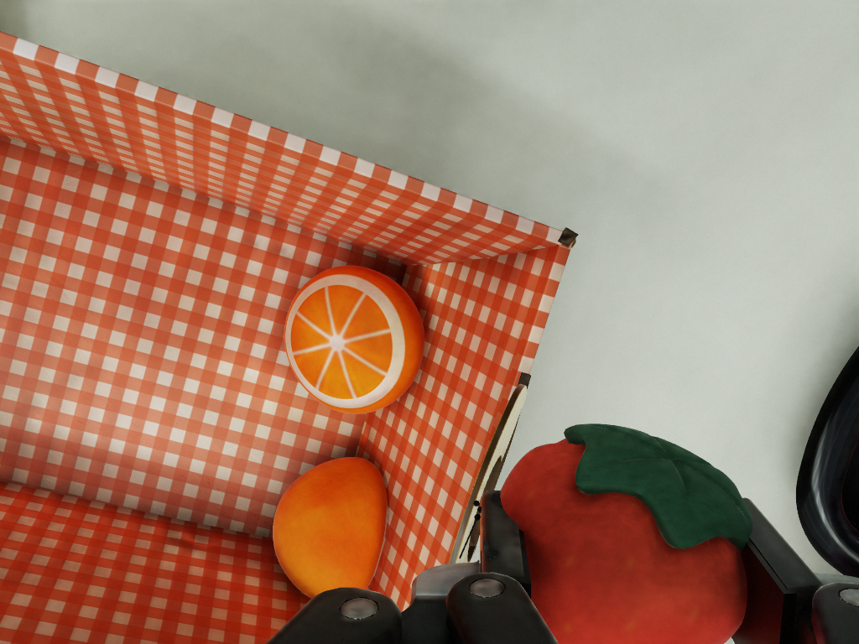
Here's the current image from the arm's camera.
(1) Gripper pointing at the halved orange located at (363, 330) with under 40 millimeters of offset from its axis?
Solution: no
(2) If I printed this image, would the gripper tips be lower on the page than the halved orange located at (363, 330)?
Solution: Yes.
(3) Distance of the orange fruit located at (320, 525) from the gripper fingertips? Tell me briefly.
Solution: Looks like 159 millimeters.
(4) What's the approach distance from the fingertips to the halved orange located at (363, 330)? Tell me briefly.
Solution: The halved orange located at (363, 330): 137 millimeters.
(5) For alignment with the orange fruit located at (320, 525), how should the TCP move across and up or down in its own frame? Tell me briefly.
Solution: Go 81 millimeters to the left and 57 millimeters down.
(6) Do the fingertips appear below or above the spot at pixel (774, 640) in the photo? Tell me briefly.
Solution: In the photo, the fingertips are above the spot at pixel (774, 640).
